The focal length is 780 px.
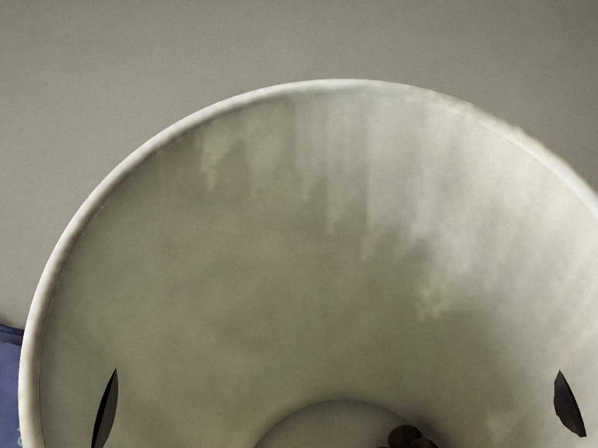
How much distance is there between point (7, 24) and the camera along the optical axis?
34.4 cm

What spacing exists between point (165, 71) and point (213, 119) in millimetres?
210

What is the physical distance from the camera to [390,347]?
0.187m

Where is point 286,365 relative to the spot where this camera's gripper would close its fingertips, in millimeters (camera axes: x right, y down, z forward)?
(-9, 9, 45)

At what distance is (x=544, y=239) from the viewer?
128 millimetres

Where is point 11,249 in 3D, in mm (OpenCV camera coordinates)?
(-104, 9, 282)

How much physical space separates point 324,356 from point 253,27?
0.190 meters

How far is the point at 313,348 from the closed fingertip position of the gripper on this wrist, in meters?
0.043

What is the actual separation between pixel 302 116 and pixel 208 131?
0.054 ft

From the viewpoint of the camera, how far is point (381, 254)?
16.1cm

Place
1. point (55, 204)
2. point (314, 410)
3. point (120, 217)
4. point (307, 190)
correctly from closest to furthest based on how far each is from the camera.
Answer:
point (120, 217)
point (307, 190)
point (314, 410)
point (55, 204)

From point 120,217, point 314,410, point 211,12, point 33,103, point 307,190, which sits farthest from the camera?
point 211,12

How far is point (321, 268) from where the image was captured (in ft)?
0.548

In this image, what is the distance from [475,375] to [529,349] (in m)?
0.027

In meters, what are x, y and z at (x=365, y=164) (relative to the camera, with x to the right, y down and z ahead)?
(0.012, -0.011, 0.142)

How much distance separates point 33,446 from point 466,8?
296mm

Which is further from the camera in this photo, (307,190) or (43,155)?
(43,155)

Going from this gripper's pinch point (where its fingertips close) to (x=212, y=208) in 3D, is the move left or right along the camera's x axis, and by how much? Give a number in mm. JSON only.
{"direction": "left", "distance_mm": 22}

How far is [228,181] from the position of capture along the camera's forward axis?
139 mm

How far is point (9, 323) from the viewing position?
0.872 ft

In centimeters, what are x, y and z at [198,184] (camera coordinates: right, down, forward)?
(-1.7, -0.7, 13.6)

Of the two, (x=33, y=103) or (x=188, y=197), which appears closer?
(x=188, y=197)

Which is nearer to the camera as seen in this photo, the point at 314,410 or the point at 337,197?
the point at 337,197

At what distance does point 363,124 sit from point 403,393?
0.091m

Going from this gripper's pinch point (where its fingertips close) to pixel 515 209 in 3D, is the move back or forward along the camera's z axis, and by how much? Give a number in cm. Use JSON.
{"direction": "back", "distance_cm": 1.8}

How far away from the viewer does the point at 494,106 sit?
31.5 centimetres

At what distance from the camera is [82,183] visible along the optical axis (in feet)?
0.975
